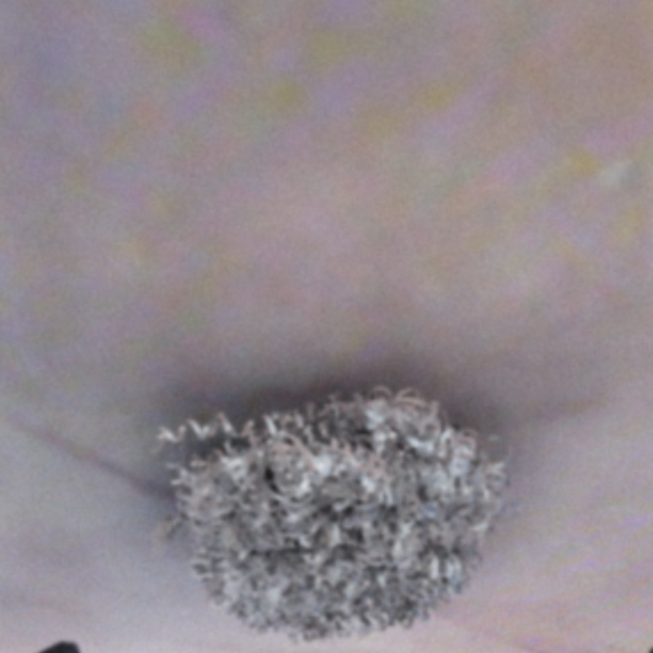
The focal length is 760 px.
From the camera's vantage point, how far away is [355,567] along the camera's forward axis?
106 millimetres

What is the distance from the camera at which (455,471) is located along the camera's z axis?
0.103m

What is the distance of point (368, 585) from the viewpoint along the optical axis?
10.9cm

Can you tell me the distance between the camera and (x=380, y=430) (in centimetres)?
10.2

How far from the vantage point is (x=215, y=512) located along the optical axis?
0.337ft

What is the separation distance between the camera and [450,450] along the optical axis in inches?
4.12

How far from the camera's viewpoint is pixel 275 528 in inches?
4.04

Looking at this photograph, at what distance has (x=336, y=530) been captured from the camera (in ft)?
0.321
